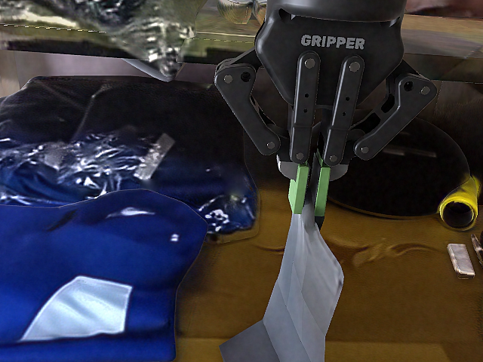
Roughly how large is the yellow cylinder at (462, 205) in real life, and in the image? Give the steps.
Physical size ≈ 5.0 cm
Edges: (451, 191), (474, 220)
Size in pixels = √((474 - 451)² + (220 - 191)²) = 37 px
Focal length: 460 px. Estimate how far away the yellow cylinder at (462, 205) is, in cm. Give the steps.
Distance from the camera = focal length · physical size / size in pixels = 460 · 5.0 / 37 = 62.2 cm
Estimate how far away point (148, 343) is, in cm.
38.4
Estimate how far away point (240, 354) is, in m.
0.394
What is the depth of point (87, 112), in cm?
63.8
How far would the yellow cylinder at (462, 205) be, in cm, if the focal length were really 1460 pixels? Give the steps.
Distance from the camera = focal length · physical size / size in pixels = 1460 · 5.0 / 37 = 197.3 cm
